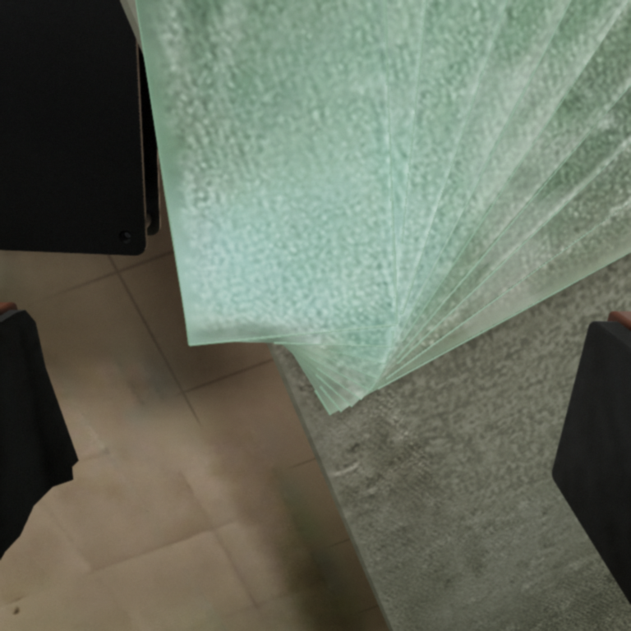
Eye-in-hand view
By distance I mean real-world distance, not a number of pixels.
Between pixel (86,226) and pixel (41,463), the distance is 18 in.
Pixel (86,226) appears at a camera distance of 18 in.
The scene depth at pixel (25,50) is 16 in.
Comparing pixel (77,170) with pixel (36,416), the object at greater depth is pixel (77,170).
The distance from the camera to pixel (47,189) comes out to 18 in.
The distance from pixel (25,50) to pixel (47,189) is 5 in.
